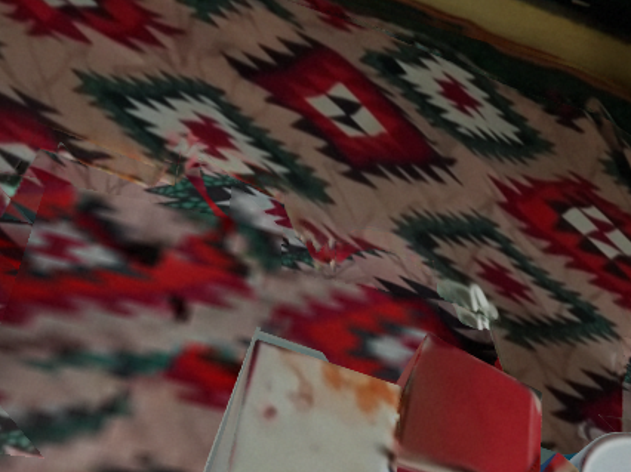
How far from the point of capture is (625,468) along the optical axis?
1.175 ft

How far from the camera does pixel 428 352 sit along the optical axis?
0.367 m

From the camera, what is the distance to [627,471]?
357 mm

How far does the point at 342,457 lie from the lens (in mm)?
317

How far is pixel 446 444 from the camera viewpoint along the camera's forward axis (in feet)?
1.102

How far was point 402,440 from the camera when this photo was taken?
1.086ft

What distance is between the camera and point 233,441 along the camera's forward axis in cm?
30.9
